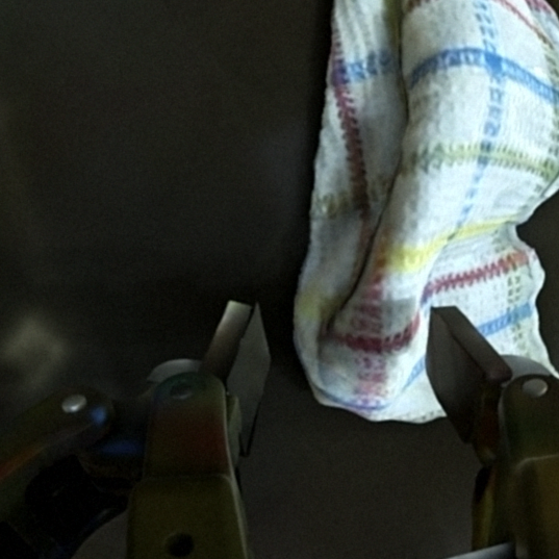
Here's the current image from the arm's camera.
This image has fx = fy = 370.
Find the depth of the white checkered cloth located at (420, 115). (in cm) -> roughly 8.9 centimetres
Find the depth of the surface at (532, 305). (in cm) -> roughly 14.4 centimetres
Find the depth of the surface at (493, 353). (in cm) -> roughly 6.8 centimetres
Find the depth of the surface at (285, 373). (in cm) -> roughly 15.0 centimetres
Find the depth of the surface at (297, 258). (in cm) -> roughly 13.9 centimetres
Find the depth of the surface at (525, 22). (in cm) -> roughly 9.0 centimetres
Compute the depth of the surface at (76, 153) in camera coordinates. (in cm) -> roughly 12.4 centimetres
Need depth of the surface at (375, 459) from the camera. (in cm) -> roughly 16.6 centimetres
